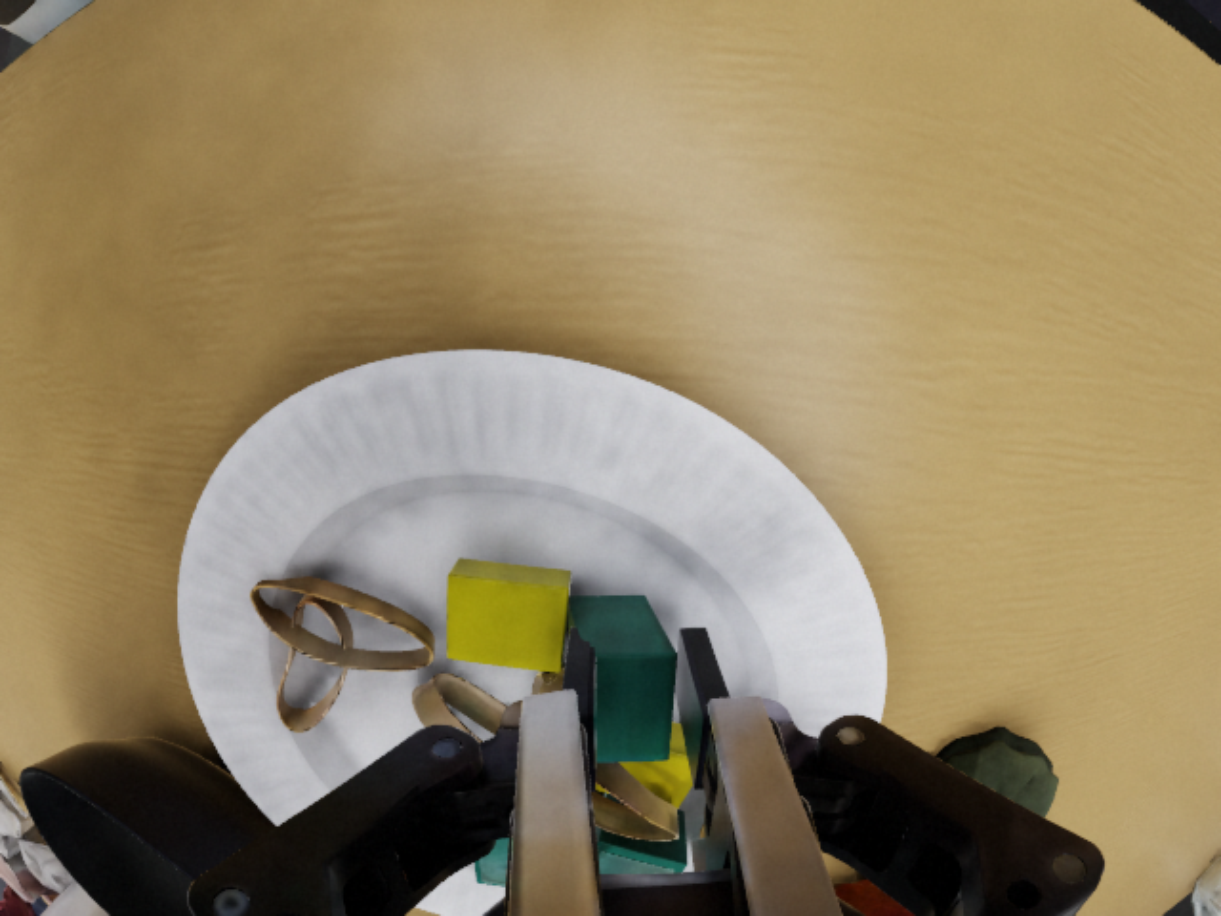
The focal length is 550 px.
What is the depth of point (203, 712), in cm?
13.7
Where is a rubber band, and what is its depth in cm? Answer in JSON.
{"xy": [321, 647], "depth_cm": 13.5}
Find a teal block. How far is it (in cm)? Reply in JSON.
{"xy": [622, 655], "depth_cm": 11.9}
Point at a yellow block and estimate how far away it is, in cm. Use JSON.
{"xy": [519, 636], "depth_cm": 13.9}
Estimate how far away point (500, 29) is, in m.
0.119
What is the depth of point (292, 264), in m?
0.132
